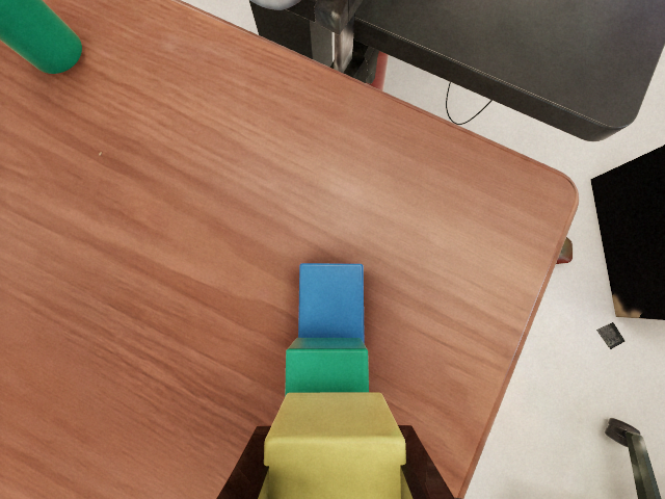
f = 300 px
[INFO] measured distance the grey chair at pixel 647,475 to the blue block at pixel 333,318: 1.05 m.
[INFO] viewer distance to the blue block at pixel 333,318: 0.14 m.
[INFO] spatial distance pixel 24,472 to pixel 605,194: 1.24 m.
